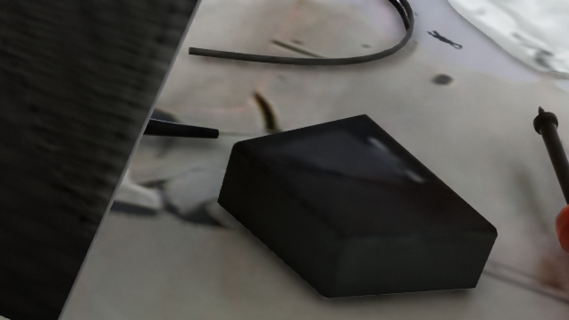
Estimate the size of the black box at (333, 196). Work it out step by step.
True span ≈ 10.2 cm
Endpoints: (264, 135), (441, 290)
Span in the image = √((441 - 264)² + (290 - 135)²) = 235 px
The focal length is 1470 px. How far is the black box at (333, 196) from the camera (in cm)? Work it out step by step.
Distance from the camera = focal length · true span / span in the image = 1470 · 10.2 / 235 = 63.8 cm
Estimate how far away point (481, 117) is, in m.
0.784
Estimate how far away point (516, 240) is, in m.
0.697
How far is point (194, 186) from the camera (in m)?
0.660
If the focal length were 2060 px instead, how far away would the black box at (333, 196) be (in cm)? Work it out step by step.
Distance from the camera = focal length · true span / span in the image = 2060 · 10.2 / 235 = 89.4 cm
